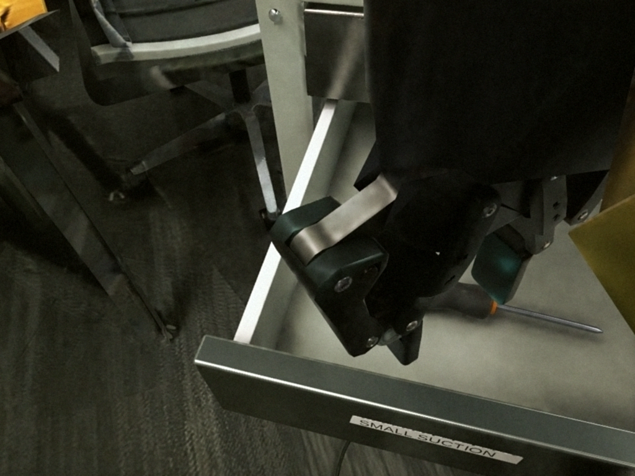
What's the depth to the surface at (x=125, y=450) (centimetres)?
96.9 centimetres
Is the surface at (x=201, y=123) or the surface at (x=461, y=232) the nearer one?
the surface at (x=461, y=232)
Depth check: is the surface at (x=180, y=295) in front of the surface at (x=227, y=39) from the camera's point of view? Return a boolean.
false
camera to the surface at (x=302, y=10) longer than camera to the surface at (x=197, y=145)? Return a boolean.
false
dist the surface at (x=180, y=295) to the surface at (x=227, y=39) (centimetres)?
58.8 centimetres
Roughly how far is the surface at (x=201, y=123) from the surface at (x=125, y=450) in the actual scene (centimetres)?
93.1 centimetres
